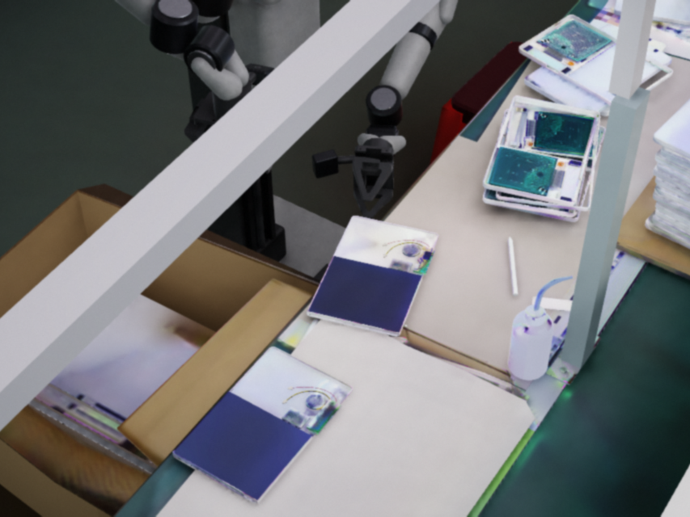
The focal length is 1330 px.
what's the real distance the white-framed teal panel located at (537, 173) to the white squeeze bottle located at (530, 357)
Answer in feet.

~1.3 feet

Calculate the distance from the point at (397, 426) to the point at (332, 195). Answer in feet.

~4.9 feet

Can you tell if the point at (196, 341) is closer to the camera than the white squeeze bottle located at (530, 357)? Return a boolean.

False

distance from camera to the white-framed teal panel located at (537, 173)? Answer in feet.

~7.3 feet

